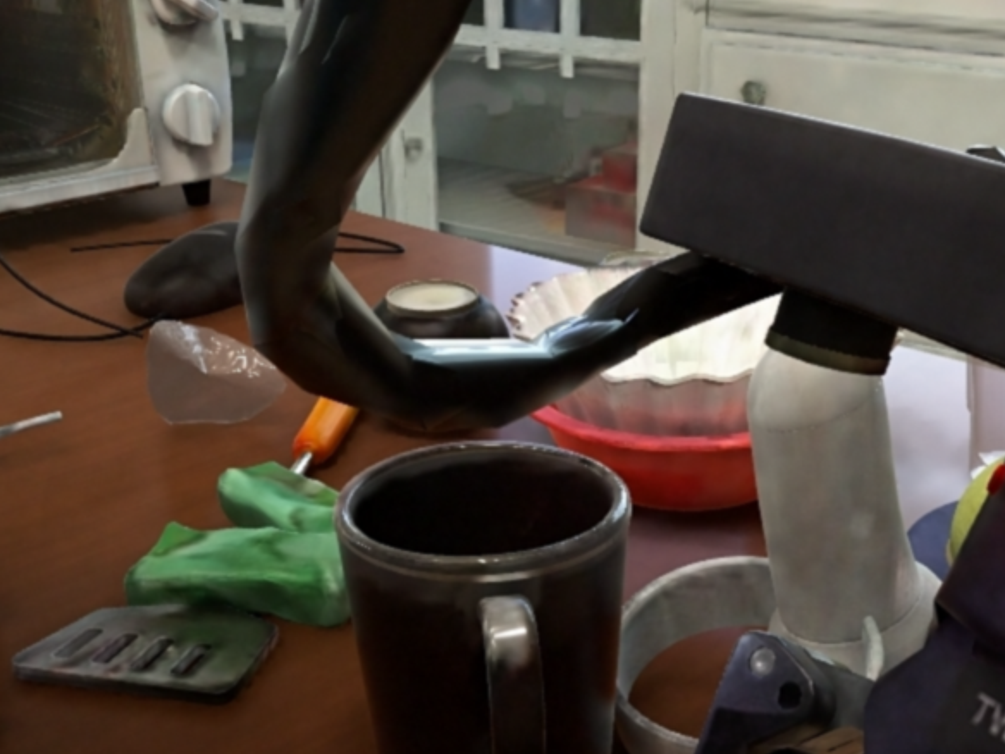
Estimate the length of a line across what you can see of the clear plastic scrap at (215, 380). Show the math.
Physical span ≈ 4.1 cm
Endpoints: (215, 330), (215, 423)
Span in pixels = 423 - 330 = 93 px
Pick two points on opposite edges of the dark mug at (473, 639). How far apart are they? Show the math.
Physical span ≈ 6.8 cm
Endpoints: (354, 639), (619, 639)
Span in pixels = 619 - 354 = 265 px
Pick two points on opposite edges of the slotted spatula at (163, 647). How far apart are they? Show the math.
Physical span ≈ 7.1 cm
Endpoints: (55, 633), (263, 661)
Span in pixels = sqrt((263 - 55)^2 + (661 - 633)^2) = 210 px
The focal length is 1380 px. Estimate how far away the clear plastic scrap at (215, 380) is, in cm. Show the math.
Distance from the camera = focal length * physical span / span in pixels = 1380 * 4.1 / 93 = 60.8 cm
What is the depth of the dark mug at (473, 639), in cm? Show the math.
Distance from the camera = focal length * physical span / span in pixels = 1380 * 6.8 / 265 = 35.4 cm
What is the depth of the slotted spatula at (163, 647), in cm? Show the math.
Distance from the camera = focal length * physical span / span in pixels = 1380 * 7.1 / 210 = 46.7 cm
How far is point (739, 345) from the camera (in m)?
0.61
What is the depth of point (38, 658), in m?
0.44
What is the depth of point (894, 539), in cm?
37.5
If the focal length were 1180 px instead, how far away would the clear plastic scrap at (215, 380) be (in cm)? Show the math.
Distance from the camera = focal length * physical span / span in pixels = 1180 * 4.1 / 93 = 52.0 cm
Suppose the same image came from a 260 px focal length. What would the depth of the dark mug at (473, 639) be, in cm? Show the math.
Distance from the camera = focal length * physical span / span in pixels = 260 * 6.8 / 265 = 6.7 cm
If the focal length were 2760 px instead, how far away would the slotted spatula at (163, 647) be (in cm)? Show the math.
Distance from the camera = focal length * physical span / span in pixels = 2760 * 7.1 / 210 = 93.3 cm
